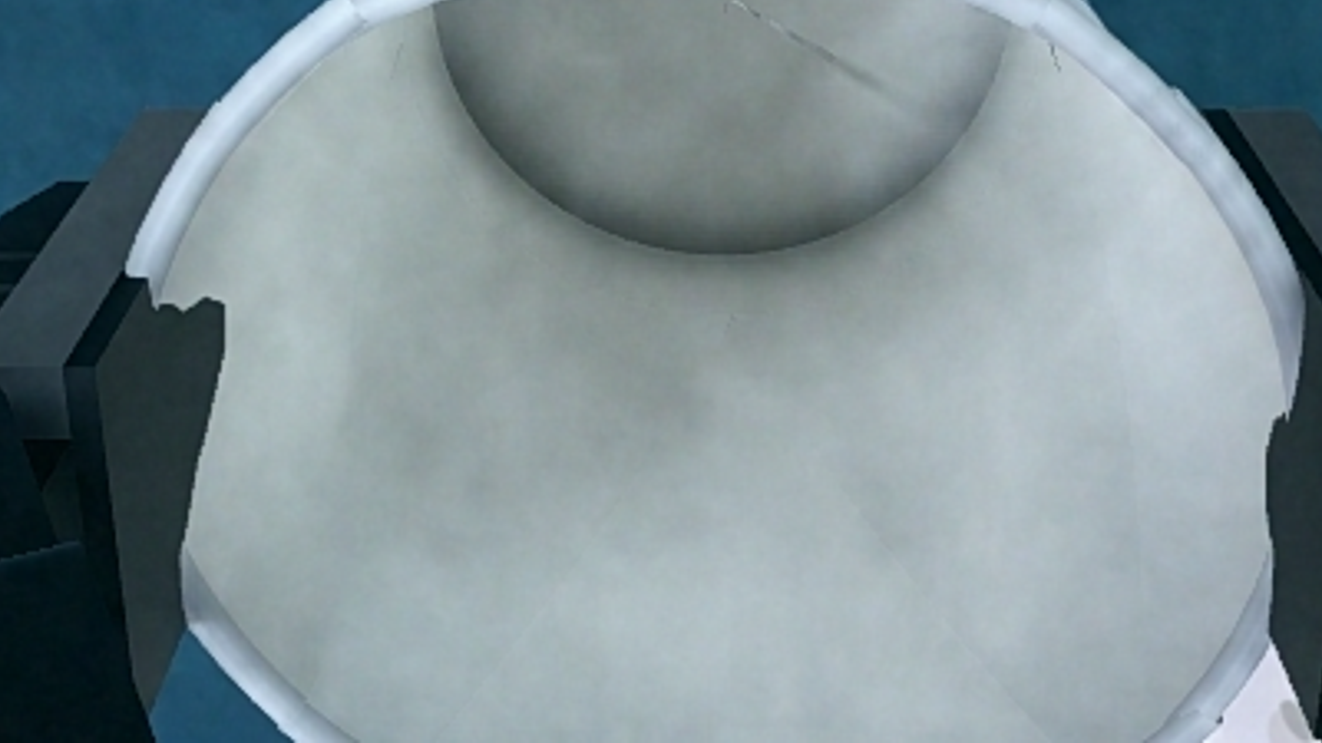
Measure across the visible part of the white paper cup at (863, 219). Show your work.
True size ≈ 5.9 cm
Opposite edges: (145, 219), (1272, 219)
Size in pixels = 1272 - 145 = 1127 px
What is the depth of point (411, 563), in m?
0.136
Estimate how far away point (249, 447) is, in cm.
12.6
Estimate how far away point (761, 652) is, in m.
0.140
